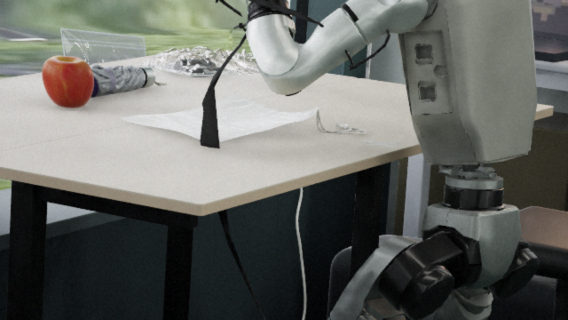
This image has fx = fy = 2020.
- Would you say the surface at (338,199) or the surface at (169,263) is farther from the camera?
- Of the surface at (338,199) and the surface at (169,263), the one farther from the camera is the surface at (338,199).
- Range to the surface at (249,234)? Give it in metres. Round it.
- In this image, the depth of the surface at (249,234) is roughly 4.5 m.
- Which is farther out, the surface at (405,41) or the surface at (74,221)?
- Between the surface at (405,41) and the surface at (74,221), the object deeper in the scene is the surface at (74,221).
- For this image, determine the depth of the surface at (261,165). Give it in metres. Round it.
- The surface at (261,165) is at a depth of 2.8 m.
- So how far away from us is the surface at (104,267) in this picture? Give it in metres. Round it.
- The camera sees the surface at (104,267) at a depth of 4.1 m.
